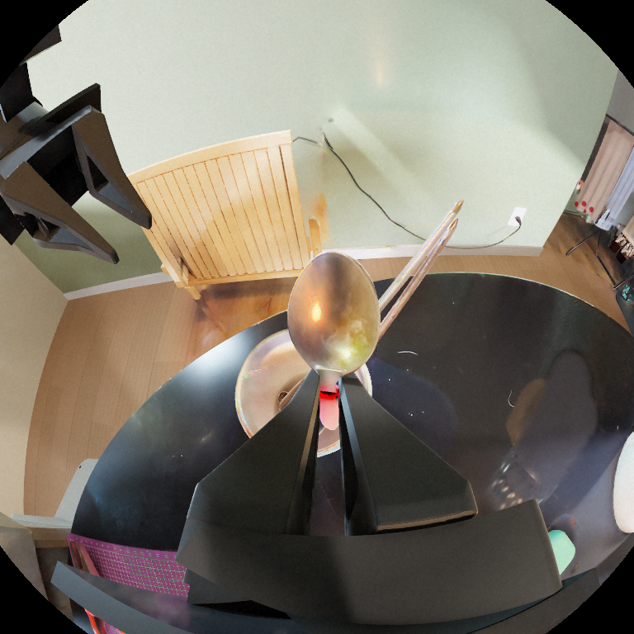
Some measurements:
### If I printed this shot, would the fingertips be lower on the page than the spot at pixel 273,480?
No.

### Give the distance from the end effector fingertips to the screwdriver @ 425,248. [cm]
6.9 centimetres.

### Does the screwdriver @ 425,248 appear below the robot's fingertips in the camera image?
No.

